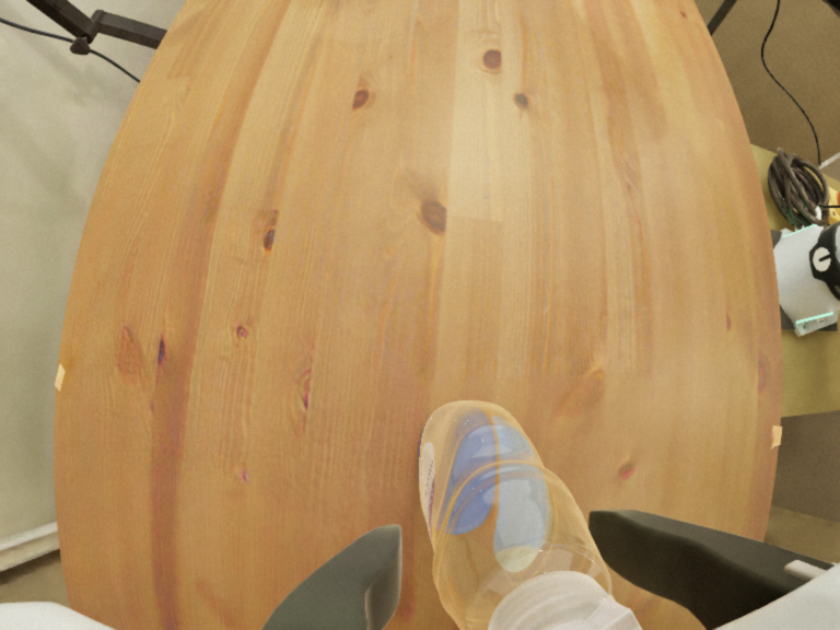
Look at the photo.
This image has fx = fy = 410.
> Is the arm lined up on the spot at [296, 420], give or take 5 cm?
No.
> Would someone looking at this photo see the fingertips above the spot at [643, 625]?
Yes.
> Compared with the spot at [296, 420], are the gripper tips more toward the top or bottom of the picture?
The gripper tips are nearer the bottom of the picture than the spot at [296, 420].
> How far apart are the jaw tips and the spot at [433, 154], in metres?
The gap is 0.297 m.
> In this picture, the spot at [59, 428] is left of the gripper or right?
Pretty sure it's left.
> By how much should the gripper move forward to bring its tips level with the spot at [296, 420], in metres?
0.163 m.
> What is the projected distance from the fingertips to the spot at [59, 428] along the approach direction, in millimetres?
Looks like 162 mm.
